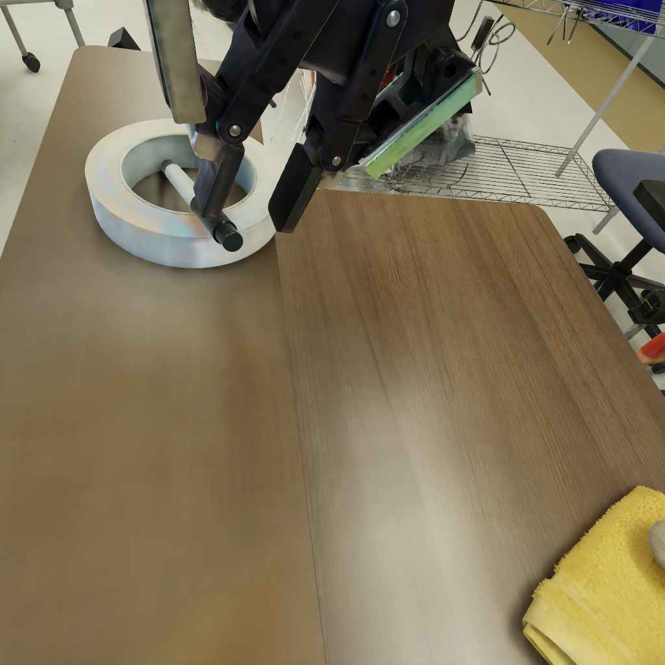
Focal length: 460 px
farther from camera: the marker @ <171, 167> than the spot at <17, 278>? Answer yes or no.
Answer:
yes
i need the depth for the spot at <655, 555>
Use mm.
Answer:
approximately 319 millimetres
Could you check which is nearer to the camera, the spot at <4, 614> or the spot at <100, 310>?
Answer:
the spot at <4, 614>
Of the spot at <434, 243> and the spot at <304, 298>, which has the smaller depth?
Answer:
the spot at <304, 298>
The spot at <100, 310> to the marker @ <171, 167>, how far (mm)?
Answer:
approximately 106 millimetres
